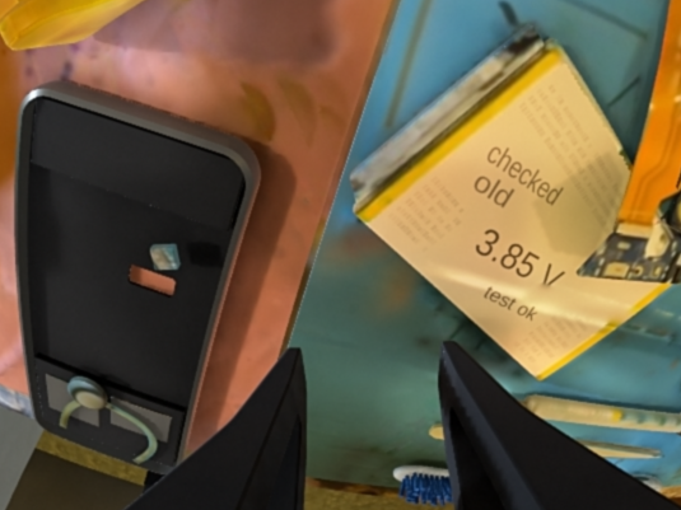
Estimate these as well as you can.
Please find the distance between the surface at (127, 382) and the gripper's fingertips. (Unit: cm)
~10.3cm
